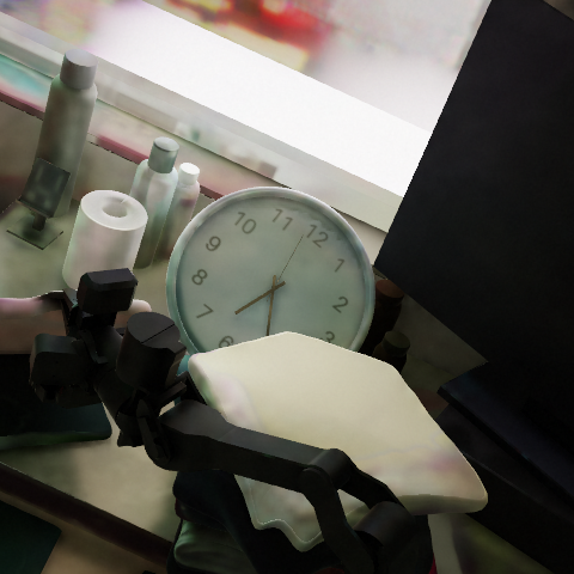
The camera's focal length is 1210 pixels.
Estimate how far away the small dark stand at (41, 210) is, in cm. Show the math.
Real size ≈ 12.8 cm
Edge pixels: (26, 241), (62, 169)
Size in the image = √((62 - 26)² + (241 - 169)²) = 80 px
Distance from the camera = focal length · real size / size in the image = 1210 · 12.8 / 80 = 193.6 cm
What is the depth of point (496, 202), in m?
1.674
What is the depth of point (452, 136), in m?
1.693
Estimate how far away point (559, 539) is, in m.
1.653
